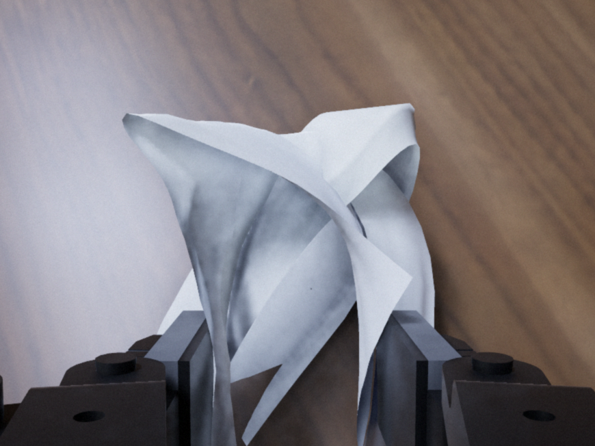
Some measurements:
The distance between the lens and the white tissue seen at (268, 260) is 134 millimetres.
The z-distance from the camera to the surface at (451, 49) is 214 millimetres.
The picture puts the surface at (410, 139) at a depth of 144 millimetres.
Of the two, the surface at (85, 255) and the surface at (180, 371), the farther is the surface at (85, 255).
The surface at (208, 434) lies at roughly 111 millimetres from the camera.
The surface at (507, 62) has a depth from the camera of 212 millimetres.
